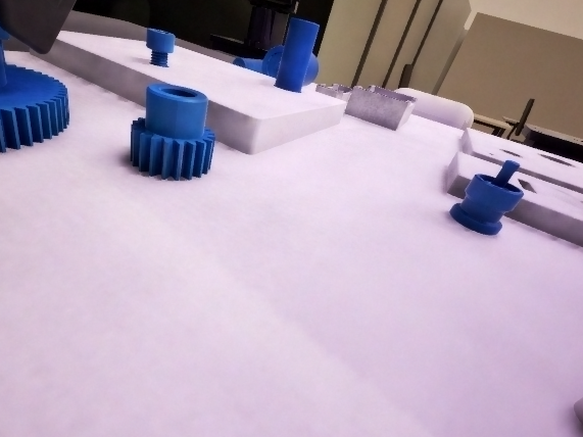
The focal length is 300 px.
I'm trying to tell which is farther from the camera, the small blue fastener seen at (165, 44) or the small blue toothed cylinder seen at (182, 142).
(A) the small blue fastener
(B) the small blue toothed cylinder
A
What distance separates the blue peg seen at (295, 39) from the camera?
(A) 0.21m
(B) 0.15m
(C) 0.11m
B
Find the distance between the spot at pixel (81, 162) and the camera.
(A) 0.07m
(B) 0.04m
A
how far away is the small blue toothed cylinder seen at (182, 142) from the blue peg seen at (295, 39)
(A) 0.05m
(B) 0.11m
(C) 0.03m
B
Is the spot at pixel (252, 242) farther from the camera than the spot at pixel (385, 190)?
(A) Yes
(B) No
B
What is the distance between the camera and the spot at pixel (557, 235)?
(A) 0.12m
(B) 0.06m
A
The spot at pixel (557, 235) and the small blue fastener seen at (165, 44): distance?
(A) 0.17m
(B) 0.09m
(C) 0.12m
A
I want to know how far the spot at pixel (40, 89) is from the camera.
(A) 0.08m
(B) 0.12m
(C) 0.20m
A
